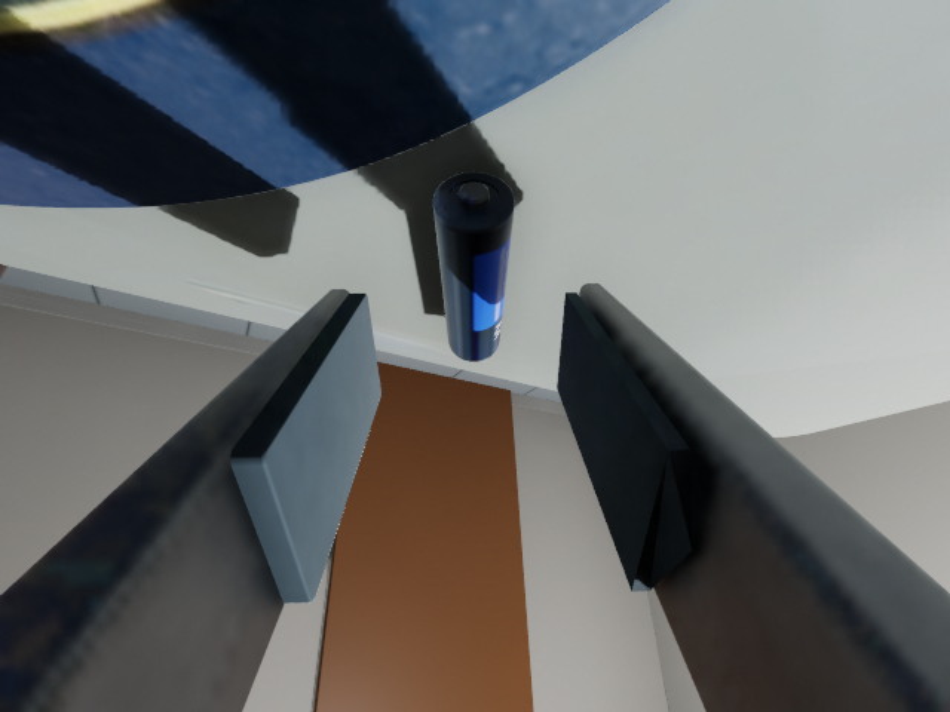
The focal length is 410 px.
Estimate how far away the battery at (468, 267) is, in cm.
7.8
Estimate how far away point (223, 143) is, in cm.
6.6
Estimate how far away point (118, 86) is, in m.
0.06
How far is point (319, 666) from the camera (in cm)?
130.7
